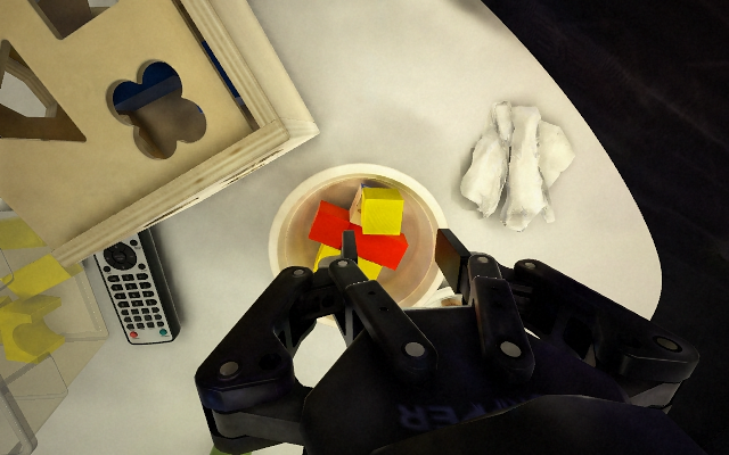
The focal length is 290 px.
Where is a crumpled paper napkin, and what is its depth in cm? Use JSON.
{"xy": [546, 146], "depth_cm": 27.5}
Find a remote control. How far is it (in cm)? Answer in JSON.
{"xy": [147, 315], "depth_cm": 29.7}
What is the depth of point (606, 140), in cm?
103.2
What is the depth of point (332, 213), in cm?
25.8
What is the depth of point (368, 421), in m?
0.065
